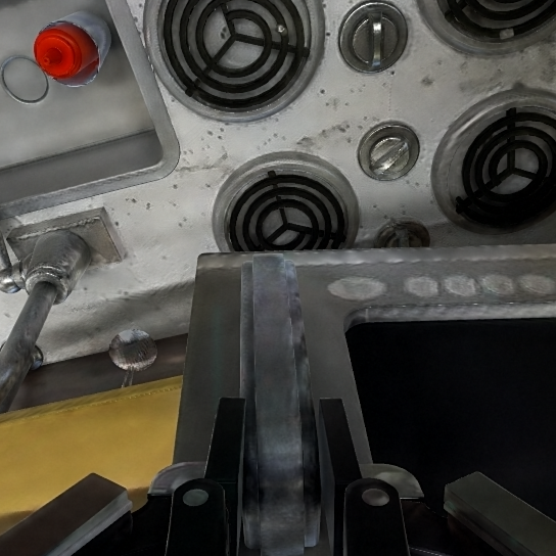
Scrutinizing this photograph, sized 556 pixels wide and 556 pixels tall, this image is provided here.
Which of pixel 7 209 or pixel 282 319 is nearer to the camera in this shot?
pixel 282 319

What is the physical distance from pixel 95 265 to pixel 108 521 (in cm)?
44.5

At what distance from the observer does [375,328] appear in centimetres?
23.1

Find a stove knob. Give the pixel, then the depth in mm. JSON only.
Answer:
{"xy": [390, 146], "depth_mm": 471}

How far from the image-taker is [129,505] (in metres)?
0.100

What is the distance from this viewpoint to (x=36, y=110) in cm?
51.6

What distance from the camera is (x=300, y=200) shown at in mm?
501

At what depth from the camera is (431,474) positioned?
174 millimetres

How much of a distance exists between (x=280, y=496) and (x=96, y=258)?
418 millimetres

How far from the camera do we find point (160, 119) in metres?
0.458

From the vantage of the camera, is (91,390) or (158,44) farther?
(91,390)

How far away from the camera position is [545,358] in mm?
217

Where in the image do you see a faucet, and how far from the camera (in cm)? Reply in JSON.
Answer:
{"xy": [33, 317], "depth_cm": 41.9}

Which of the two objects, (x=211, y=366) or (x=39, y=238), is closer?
(x=211, y=366)

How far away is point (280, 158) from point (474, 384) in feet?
1.017

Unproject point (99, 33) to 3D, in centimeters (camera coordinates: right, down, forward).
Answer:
(-14.0, -19.2, 44.3)

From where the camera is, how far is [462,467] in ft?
0.579

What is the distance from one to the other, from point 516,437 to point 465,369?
0.033 m

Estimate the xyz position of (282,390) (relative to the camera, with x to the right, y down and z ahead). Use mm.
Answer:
(1, 30, 148)
